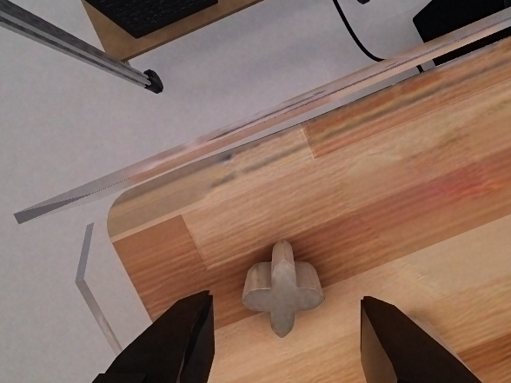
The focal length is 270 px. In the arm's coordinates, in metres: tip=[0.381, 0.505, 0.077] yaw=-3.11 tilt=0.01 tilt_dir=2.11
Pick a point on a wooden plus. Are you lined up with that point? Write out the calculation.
Wooden plus: at (297, 287)
Spot straight below the gripper: (285, 302)
Gap right in the image ≈ 0.004 m
Gap up in the image ≈ 0.006 m
Image right, in the arm's axes = (cos(yaw), sin(yaw)) = (cos(-3.11), sin(-3.11)) = (-1.000, -0.032)
Image up, in the arm's axes = (-sin(yaw), cos(yaw)) = (0.032, -1.000)
Move = gap right · image right + gap up · image up = 0.004 · (-1.000, -0.032) + 0.006 · (0.032, -1.000) = (-0.004, -0.006) m
Target = tip + move = (0.381, 0.505) + (-0.004, -0.006) = (0.377, 0.499) m
Length of the move = √((-0.004)² + (-0.006)²) = 0.007 m
Lined up (within 0.02 m)? 0.007 < 0.02, so yes
